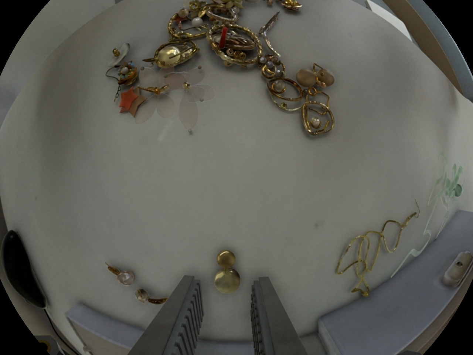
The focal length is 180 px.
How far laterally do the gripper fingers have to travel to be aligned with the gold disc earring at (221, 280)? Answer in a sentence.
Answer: The off-center distance of the gold disc earring at (221, 280) from the gripper centerline is 0.3 centimeters to the left.
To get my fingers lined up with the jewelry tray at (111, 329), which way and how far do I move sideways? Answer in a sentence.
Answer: The left/right gap between the gripper fingers and the jewelry tray at (111, 329) measures 9.3 centimeters to the left.
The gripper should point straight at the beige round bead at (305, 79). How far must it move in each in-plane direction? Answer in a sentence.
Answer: The end effector points straight at the beige round bead at (305, 79) after shifting 4.1 centimeters to the right and 10.6 centimeters up.
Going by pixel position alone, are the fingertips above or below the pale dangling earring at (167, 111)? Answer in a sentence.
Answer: The fingertips appear below the pale dangling earring at (167, 111) in the photo.
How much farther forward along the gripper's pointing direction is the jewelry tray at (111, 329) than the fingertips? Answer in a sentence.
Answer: The axial distance from the jaws to the jewelry tray at (111, 329) is 1.0 centimeters.
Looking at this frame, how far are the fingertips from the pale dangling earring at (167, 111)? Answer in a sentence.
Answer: From the end effector fingertips to the pale dangling earring at (167, 111) it is 9.9 centimeters.
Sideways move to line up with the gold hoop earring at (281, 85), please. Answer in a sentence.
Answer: The side-to-side move that centers the gripper on the gold hoop earring at (281, 85) is 2.8 centimeters to the right.
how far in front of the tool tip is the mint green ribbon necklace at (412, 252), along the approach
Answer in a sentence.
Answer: Along where the gripper points, the separation between its tips and the mint green ribbon necklace at (412, 252) is 1.9 centimeters.
